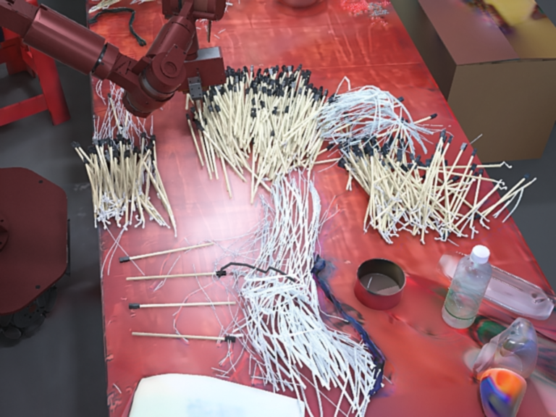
(1) Tell me the distance from the camera to the translucent tray at (525, 300). Use cm. Reply in plain English.
Solution: Its depth is about 165 centimetres.
(2) Depth check: which is nearer the camera, the surface at (107, 232) or the surface at (51, 211)? Reply in plain English.
Solution: The surface at (107, 232) is closer to the camera.
(3) Tell me which of the surface at (138, 229) and the surface at (309, 361) is more distant from the lens. Reply in plain English.
Solution: The surface at (138, 229).
(4) Need depth of the surface at (277, 388) from the camera. Use cm. Reply in plain English.
Solution: Close to 145 centimetres.
(5) Find the distance between the surface at (418, 352) and the camera. Use cm. Reply in plain English.
Solution: That's 154 centimetres.
